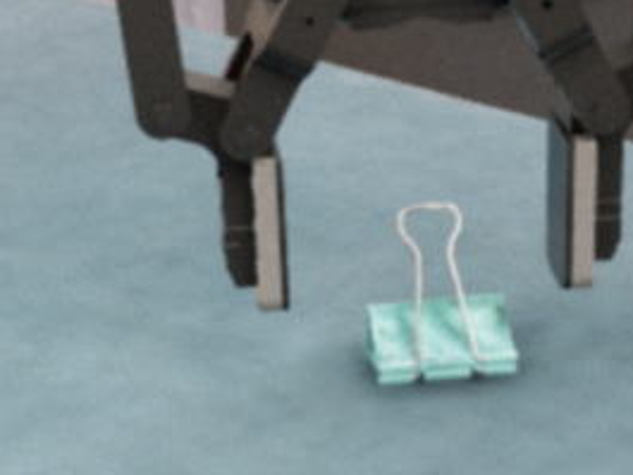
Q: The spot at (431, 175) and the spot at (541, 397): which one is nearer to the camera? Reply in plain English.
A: The spot at (541, 397) is nearer the lens.
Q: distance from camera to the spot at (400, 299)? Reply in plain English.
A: 59.9 cm, roughly.
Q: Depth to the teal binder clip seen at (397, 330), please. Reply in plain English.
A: About 55.5 cm.
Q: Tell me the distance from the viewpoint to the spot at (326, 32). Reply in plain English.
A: Roughly 51.6 cm from the viewpoint.
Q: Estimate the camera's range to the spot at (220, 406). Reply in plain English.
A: Roughly 54.5 cm from the viewpoint.
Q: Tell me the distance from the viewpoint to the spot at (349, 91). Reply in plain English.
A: It's 76.1 cm away.
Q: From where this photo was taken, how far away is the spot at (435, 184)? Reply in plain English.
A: About 67.6 cm.
